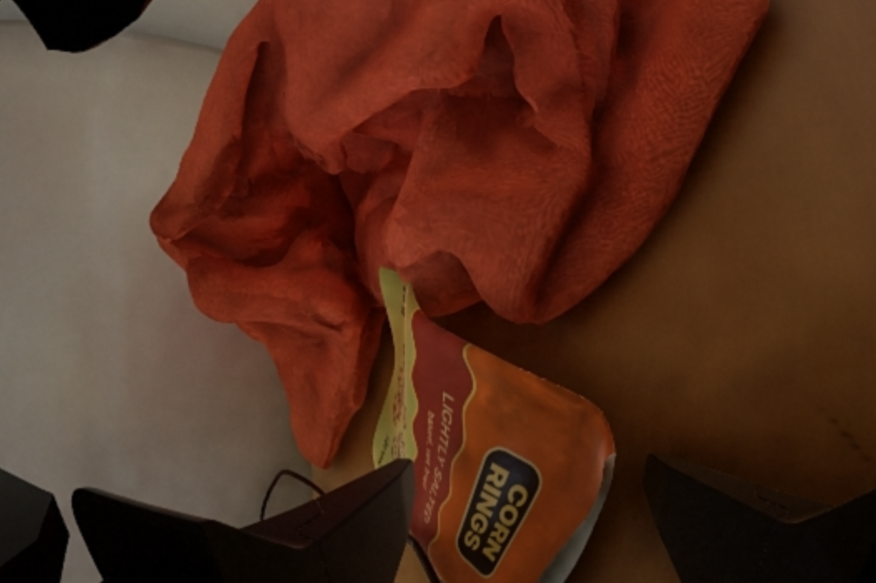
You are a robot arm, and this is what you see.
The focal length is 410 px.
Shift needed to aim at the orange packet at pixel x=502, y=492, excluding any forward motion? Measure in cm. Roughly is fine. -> 1 cm left and 2 cm down, roughly.
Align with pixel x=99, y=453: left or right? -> Left.
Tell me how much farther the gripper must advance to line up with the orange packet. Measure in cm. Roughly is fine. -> Estimated 3 cm.
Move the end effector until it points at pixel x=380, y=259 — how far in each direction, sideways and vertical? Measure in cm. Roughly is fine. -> It needs 6 cm left and 6 cm up.
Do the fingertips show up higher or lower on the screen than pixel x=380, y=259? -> In the photo, the fingertips appear lower than pixel x=380, y=259.
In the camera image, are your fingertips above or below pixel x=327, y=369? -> In the camera image, the fingertips are below pixel x=327, y=369.
